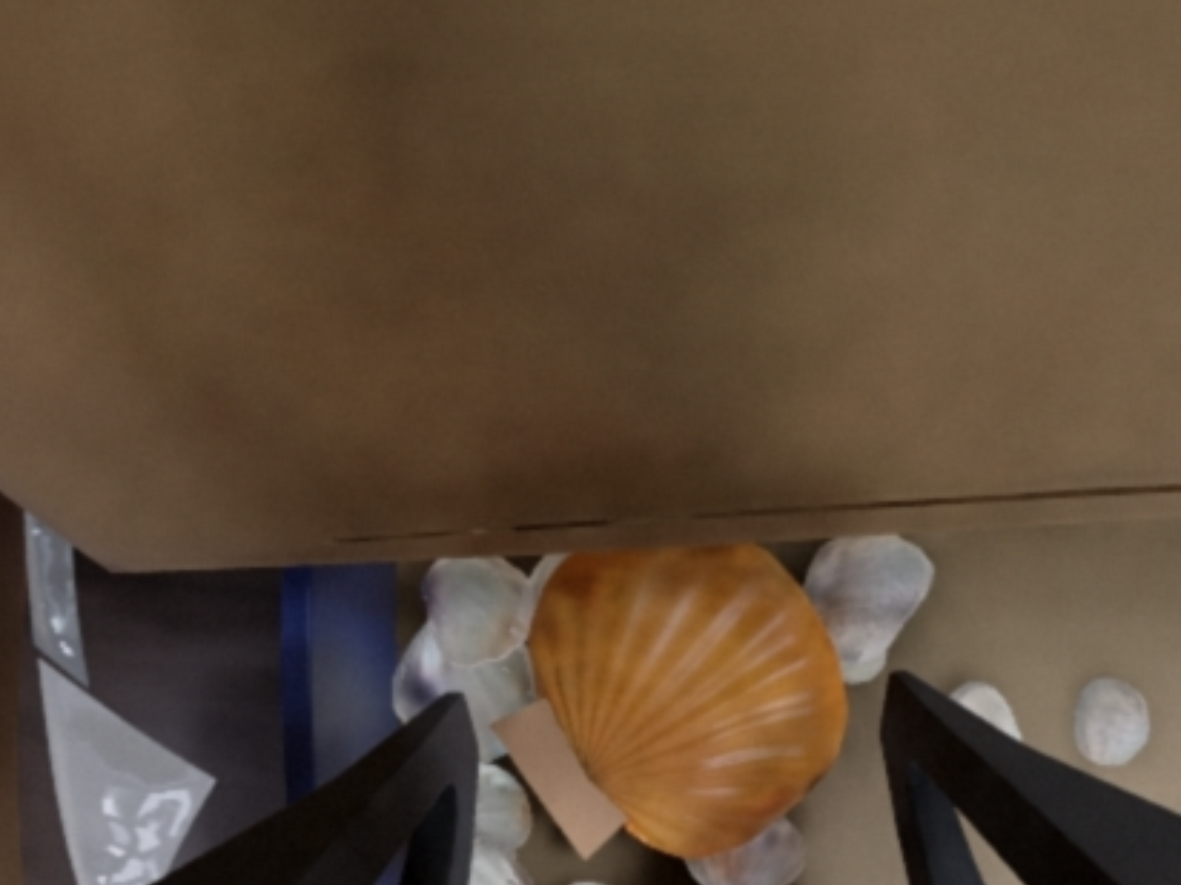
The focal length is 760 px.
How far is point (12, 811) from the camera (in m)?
0.134
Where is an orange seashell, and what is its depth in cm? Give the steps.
Location: (686, 757)
Edge pixels: (516, 712), (845, 693)
Size in the image = √((845 − 516)² + (712 − 693)²) = 330 px
Physical size ≈ 6.1 cm
Distance = focal length × physical size / size in the image = 760 × 6.1 / 330 = 14.0 cm
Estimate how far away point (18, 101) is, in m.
0.031
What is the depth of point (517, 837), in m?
0.133
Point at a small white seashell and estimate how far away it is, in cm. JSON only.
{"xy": [1119, 723], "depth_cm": 14.2}
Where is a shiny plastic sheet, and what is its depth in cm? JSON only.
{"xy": [127, 834], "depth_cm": 12.9}
